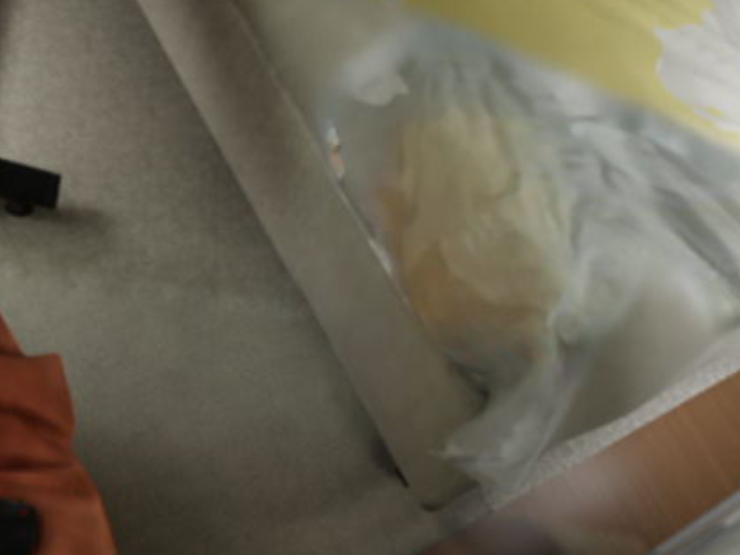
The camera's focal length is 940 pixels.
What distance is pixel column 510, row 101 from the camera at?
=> Somewhere near 5.1 ft.
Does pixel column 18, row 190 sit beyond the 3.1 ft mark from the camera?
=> yes
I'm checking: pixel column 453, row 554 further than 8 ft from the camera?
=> no
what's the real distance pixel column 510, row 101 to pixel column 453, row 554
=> Roughly 2.9 ft.
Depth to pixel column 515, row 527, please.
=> About 6.3 ft from the camera.
